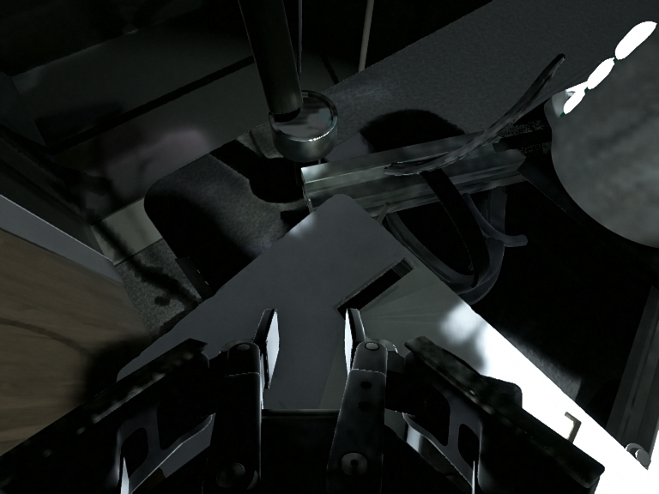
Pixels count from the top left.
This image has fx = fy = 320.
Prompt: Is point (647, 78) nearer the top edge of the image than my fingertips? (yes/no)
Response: Yes

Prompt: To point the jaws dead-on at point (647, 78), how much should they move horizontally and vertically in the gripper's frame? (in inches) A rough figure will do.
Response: right 8 and up 5

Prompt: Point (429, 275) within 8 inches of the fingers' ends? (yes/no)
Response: Yes

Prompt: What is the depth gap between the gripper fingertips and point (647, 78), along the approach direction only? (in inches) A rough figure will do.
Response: 3

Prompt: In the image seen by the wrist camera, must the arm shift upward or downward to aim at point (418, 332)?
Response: down

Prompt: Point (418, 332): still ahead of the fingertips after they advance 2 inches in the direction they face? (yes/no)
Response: No

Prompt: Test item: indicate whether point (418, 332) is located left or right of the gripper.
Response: right

